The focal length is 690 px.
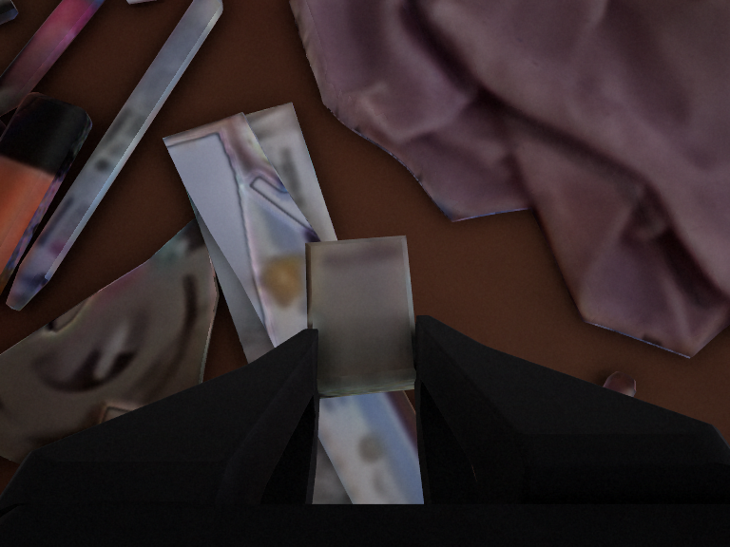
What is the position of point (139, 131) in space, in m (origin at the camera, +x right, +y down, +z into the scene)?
(-0.081, -0.051, 0.250)

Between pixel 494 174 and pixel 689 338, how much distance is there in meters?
0.086

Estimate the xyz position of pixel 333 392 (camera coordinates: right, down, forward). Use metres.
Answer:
(-0.006, 0.024, 0.137)

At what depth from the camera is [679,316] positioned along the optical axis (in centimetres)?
23.4

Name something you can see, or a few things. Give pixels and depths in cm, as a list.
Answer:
- whitish pen [56,235]: 23.5 cm

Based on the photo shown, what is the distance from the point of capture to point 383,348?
133 mm

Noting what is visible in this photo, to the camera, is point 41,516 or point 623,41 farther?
point 623,41

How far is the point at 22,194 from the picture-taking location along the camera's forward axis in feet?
0.778

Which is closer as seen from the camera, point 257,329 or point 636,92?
point 257,329

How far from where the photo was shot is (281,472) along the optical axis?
4.61 inches

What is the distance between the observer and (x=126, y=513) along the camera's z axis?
2.18 inches

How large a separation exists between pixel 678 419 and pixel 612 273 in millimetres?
183

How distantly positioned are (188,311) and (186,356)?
1.6 cm

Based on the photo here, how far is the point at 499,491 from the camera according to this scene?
2.59 inches

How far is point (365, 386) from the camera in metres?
0.135

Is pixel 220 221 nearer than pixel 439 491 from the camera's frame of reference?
No

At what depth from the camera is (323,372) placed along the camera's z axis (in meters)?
0.131
